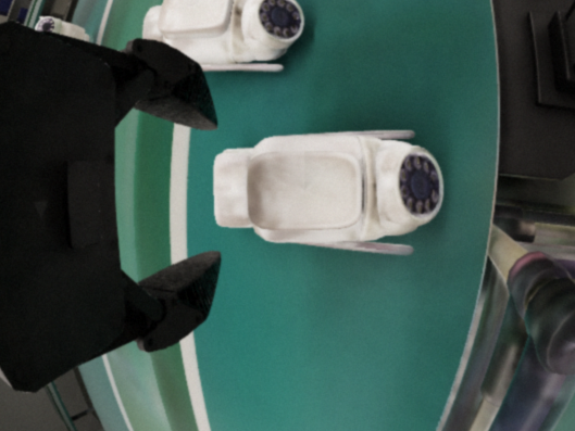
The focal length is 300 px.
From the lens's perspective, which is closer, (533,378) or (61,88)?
(61,88)

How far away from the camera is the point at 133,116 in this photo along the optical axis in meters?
0.474

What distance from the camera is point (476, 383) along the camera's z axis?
0.260 meters

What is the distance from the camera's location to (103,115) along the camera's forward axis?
0.069 m

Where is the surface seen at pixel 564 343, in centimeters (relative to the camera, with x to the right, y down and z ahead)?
(10.1, 5.2, 7.0)

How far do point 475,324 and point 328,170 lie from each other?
1.107ft

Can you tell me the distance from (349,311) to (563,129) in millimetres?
636

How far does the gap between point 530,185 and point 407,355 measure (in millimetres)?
795

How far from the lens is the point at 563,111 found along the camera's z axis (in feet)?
1.418

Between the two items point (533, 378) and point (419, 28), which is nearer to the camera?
point (533, 378)

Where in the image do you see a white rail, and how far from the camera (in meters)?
(176,195), 0.416 meters

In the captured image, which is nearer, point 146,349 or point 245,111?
point 146,349

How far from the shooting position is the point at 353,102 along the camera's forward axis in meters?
0.271

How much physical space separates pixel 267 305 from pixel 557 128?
2.287 feet

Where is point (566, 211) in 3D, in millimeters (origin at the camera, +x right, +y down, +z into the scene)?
(740, 3, 545)

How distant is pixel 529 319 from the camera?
0.094 m

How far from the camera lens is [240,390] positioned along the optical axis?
0.404 meters

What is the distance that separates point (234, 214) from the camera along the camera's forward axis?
21.2 centimetres
